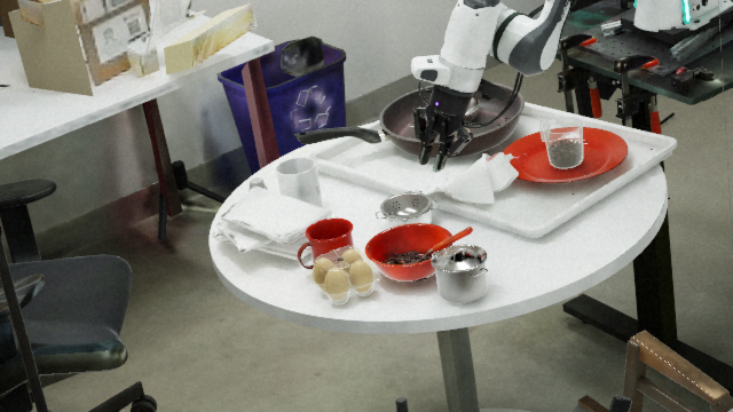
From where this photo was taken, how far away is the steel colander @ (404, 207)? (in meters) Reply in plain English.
The depth of the steel colander @ (404, 207) is 3.32 meters.
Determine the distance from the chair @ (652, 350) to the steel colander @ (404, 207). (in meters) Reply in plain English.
The actual distance between the chair @ (652, 350) and the steel colander @ (404, 207) is close to 0.60 meters.
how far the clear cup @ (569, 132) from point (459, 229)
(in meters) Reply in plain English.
Straight-line distance, the clear cup @ (569, 132) to point (459, 229): 0.35 meters.
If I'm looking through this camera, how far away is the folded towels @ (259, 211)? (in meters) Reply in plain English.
Looking through the camera, the folded towels @ (259, 211) is about 3.27 meters away.
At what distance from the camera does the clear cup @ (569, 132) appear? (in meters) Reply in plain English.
The clear cup @ (569, 132) appears at a camera distance of 3.43 meters.
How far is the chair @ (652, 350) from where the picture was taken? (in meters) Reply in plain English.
Seen from the camera, the chair @ (652, 350) lies at a depth of 2.98 meters.
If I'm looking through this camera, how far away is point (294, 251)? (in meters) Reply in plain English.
In camera coordinates, point (294, 251) has a depth of 3.20 meters.
